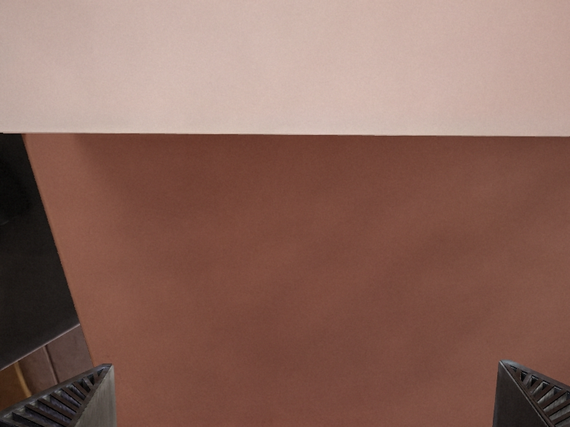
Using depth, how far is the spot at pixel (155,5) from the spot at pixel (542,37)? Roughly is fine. 14 cm.
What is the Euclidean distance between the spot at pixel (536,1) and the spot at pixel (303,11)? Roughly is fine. 8 cm.
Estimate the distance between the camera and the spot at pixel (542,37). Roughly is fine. 23 cm.
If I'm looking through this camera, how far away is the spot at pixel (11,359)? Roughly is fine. 116 cm.
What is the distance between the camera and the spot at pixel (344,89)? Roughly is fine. 24 cm.
